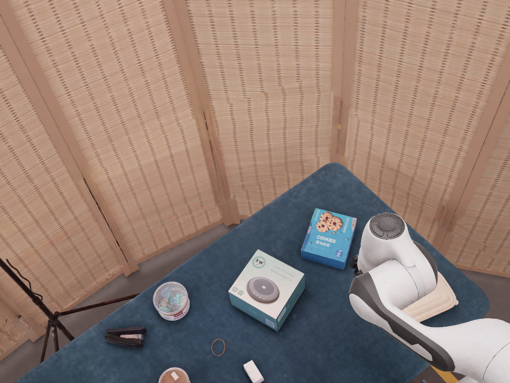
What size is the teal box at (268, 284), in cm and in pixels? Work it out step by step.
Real size ~ 18.2 cm
Edges: (250, 315), (282, 262)
Size in pixels = sqrt((282 - 250)**2 + (315 - 262)**2) = 62 px
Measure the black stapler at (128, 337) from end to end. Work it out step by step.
Real size ~ 11.1 cm
Edges: (105, 339), (143, 337)
Size in pixels = sqrt((143 - 105)**2 + (339 - 337)**2) = 38 px
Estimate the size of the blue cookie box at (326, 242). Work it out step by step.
Real size ~ 16.9 cm
Edges: (321, 263), (335, 212)
Size in pixels = sqrt((335 - 321)**2 + (263 - 212)**2) = 53 px
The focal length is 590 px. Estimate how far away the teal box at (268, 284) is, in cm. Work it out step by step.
Distance from the camera = focal length * real size / size in pixels = 590 * 18.2 / 62 = 173.2 cm
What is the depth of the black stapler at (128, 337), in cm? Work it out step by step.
Distance from the camera = focal length * real size / size in pixels = 590 * 11.1 / 38 = 172.3 cm
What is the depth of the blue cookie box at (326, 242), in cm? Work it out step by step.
Distance from the camera = focal length * real size / size in pixels = 590 * 16.9 / 53 = 188.1 cm
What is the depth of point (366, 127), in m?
2.043
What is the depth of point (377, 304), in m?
1.103
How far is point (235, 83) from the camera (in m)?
1.969
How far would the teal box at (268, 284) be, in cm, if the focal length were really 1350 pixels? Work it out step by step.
Distance from the camera = focal length * real size / size in pixels = 1350 * 18.2 / 62 = 396.3 cm
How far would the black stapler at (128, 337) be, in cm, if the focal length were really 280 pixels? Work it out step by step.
Distance from the camera = focal length * real size / size in pixels = 280 * 11.1 / 38 = 81.8 cm
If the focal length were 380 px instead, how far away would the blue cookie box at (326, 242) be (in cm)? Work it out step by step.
Distance from the camera = focal length * real size / size in pixels = 380 * 16.9 / 53 = 121.2 cm
